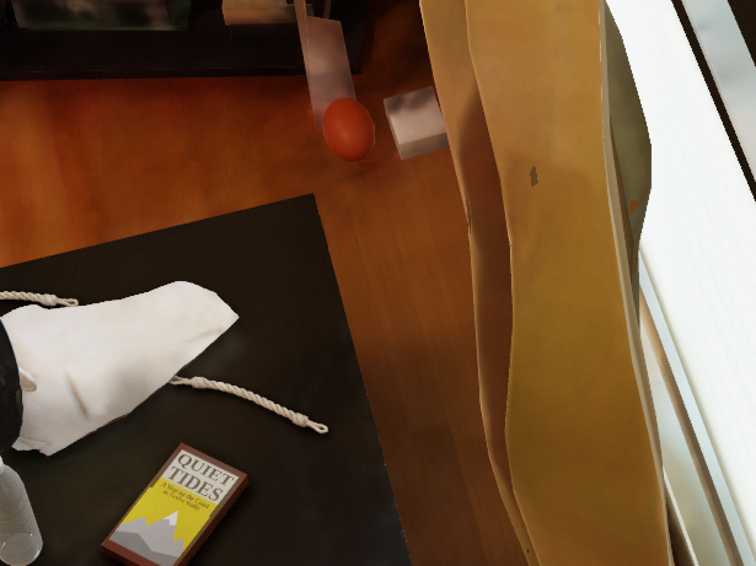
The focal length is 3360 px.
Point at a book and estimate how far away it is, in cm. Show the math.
Location: (164, 508)
Edge pixels: (143, 489), (207, 538)
Size in the image = sqrt((207 - 143)**2 + (538 - 489)**2) = 81 px
Actual size ~ 10.9 cm
Depth = focal length * actual size / size in the image = 3360 * 10.9 / 81 = 452.1 cm
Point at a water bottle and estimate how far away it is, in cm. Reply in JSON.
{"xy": [19, 550], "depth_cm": 429.4}
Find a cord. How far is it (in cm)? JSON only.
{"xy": [202, 383], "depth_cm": 445.6}
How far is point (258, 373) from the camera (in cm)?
446.9
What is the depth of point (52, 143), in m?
5.40
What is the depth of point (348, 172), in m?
5.26
